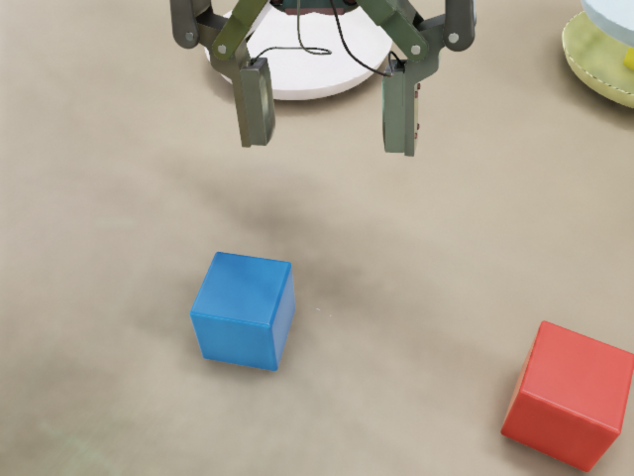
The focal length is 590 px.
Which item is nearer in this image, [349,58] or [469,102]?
[469,102]

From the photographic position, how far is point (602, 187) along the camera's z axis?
464mm

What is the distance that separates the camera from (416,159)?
495 millimetres

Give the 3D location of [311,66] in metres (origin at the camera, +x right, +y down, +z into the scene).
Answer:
(-0.005, -0.170, 0.588)

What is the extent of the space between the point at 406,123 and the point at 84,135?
33.7 cm

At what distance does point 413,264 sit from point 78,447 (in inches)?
9.50

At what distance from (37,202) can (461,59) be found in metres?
0.416

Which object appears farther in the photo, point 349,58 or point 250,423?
point 349,58

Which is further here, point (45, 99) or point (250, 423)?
point (45, 99)

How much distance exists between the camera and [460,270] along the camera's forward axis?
414 mm

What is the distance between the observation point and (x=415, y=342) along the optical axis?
1.232 feet

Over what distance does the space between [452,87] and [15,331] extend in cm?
42.2

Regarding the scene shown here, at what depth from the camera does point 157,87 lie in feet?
1.902

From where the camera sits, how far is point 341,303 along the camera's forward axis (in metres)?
0.398

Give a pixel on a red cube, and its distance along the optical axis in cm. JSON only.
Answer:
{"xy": [552, 400], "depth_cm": 29.3}

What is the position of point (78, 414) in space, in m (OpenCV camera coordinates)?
(-0.140, 0.103, 0.348)

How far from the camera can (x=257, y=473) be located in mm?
322

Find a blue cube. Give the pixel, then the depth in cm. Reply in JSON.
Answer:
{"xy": [257, 327], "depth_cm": 33.0}

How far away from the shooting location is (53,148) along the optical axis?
52.0 cm
